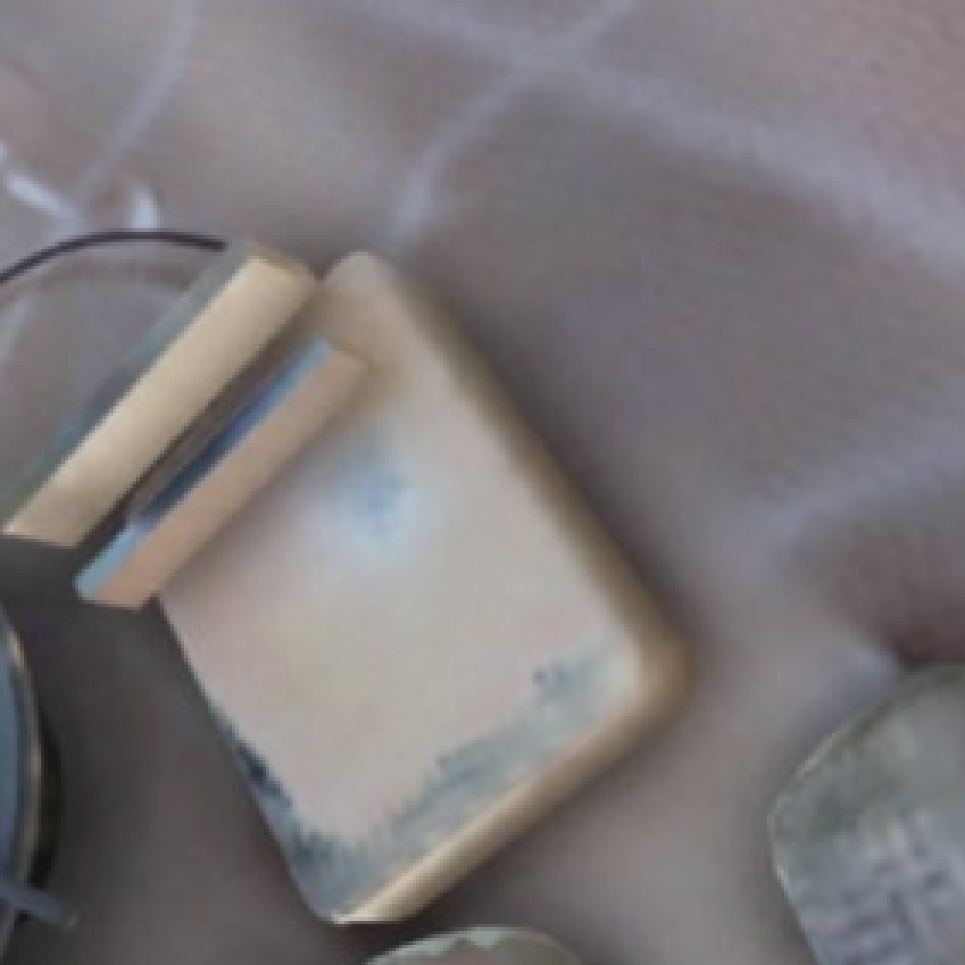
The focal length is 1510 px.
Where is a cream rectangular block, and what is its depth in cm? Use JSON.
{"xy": [387, 581], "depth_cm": 11.5}
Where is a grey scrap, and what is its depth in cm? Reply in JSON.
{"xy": [929, 833], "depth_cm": 8.5}
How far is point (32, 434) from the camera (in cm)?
16.1
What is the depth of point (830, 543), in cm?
10.3
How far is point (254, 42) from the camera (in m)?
0.16
